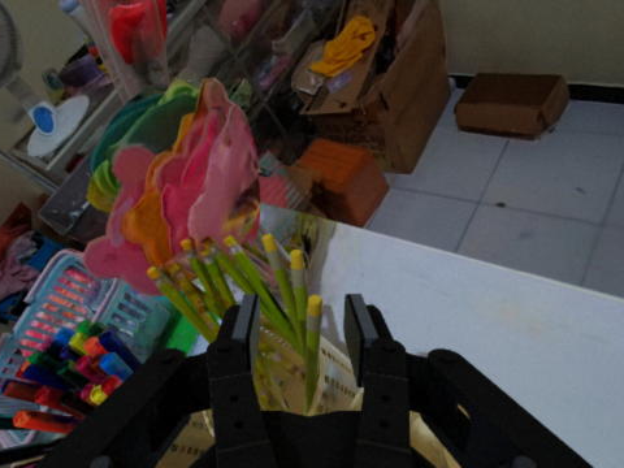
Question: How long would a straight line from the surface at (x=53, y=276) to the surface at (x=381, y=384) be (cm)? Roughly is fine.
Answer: About 39 centimetres, straight-line.

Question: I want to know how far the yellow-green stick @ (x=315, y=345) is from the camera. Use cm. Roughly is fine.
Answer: 19 centimetres, roughly.

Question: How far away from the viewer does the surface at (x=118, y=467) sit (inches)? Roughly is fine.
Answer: Roughly 4 inches.

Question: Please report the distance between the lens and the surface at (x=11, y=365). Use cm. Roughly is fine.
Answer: The camera is 35 centimetres from the surface at (x=11, y=365).

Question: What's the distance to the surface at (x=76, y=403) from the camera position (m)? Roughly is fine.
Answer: Looks like 0.20 metres.

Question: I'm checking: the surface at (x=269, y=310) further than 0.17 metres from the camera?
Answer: yep

